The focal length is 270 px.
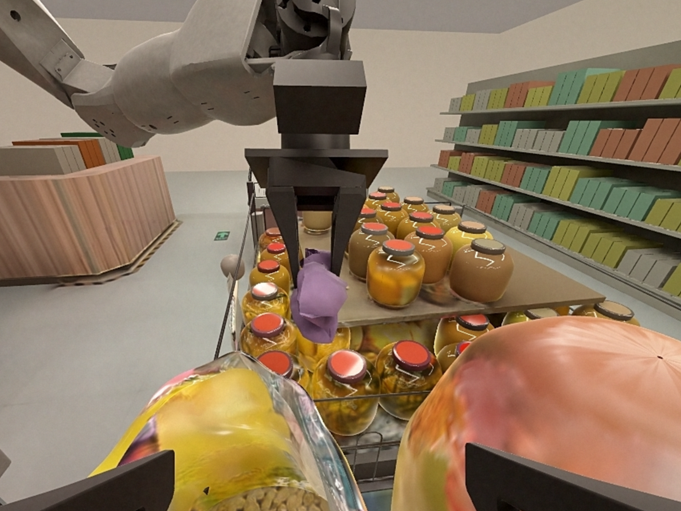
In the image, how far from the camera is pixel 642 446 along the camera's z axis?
0.147 metres

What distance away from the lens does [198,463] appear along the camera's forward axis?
0.976 feet

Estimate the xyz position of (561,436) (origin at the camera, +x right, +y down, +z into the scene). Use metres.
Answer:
(0.120, 0.102, 0.162)

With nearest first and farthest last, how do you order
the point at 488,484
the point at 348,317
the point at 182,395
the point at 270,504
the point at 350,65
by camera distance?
the point at 488,484
the point at 350,65
the point at 182,395
the point at 270,504
the point at 348,317

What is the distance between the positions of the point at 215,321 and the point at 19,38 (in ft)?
5.517

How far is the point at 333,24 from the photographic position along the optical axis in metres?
0.197

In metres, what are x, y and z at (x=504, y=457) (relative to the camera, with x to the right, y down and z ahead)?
(0.039, 0.049, 0.069)

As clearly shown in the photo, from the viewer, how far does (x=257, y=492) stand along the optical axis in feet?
1.177

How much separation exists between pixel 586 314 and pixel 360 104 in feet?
2.839

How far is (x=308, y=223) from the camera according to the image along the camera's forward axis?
3.464 feet

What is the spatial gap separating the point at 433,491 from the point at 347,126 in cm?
25.2

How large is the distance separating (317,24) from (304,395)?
0.965 ft

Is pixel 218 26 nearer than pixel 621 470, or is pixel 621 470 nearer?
pixel 621 470

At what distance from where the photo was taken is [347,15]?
0.712 feet

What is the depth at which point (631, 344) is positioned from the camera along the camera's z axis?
0.635ft

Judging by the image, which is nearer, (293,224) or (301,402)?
(293,224)

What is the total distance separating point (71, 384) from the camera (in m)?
1.256

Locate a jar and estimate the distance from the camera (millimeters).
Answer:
[488, 279], 630 millimeters
